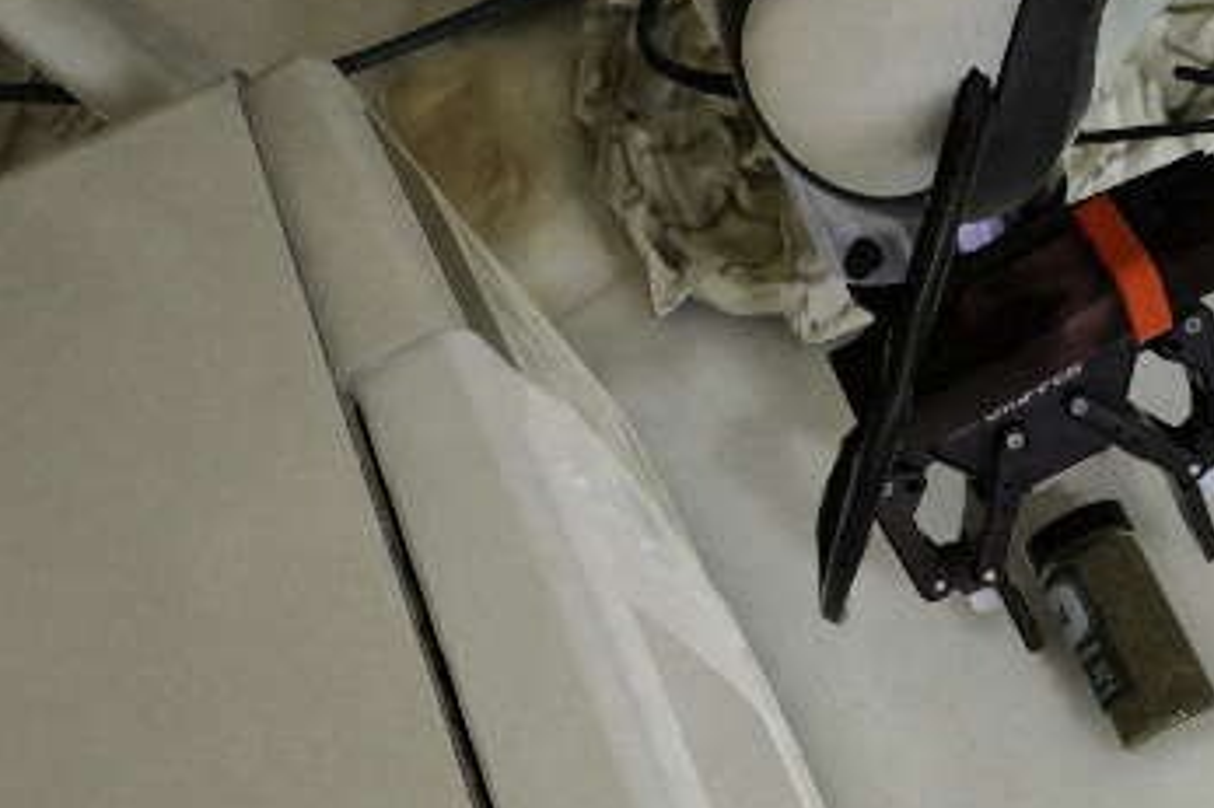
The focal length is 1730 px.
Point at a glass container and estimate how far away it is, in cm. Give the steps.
Location: (1159, 655)
Endpoints: (1081, 542), (1178, 737)
Apparent size = √((1178 − 1081)² + (737 − 542)²) = 218 px
Physical size ≈ 8.5 cm
Distance = focal length × physical size / apparent size = 1730 × 8.5 / 218 = 67.5 cm
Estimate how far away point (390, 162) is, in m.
0.479
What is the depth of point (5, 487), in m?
0.453
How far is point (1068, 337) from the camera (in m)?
0.512
